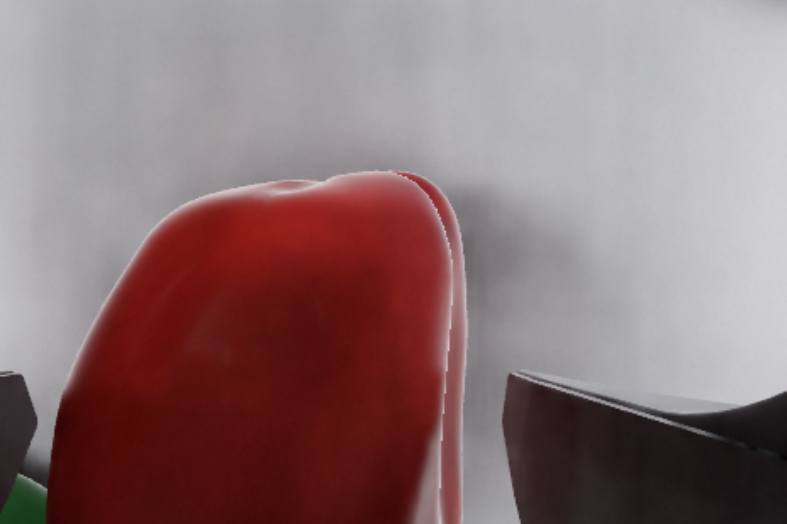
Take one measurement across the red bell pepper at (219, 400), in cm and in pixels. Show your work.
Real size: about 6.1 cm
Endpoints: (61, 400), (462, 400)
Size in pixels = 462 - 61 = 401 px
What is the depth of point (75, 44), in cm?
15.4
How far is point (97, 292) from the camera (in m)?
0.162
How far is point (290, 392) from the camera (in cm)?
10.8
